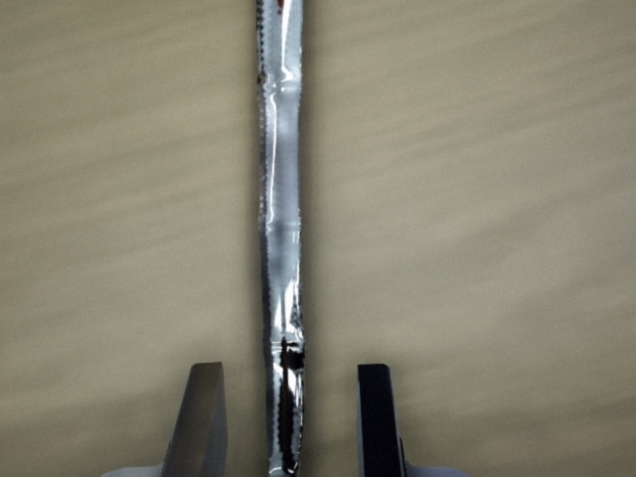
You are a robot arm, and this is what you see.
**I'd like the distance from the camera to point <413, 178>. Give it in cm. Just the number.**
16.9

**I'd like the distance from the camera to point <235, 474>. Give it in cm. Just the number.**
16.9

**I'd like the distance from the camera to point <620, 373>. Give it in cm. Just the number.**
16.9

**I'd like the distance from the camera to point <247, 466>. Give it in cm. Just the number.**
16.9

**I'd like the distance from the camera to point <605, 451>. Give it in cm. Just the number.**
16.9

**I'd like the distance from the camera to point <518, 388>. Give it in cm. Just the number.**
16.9

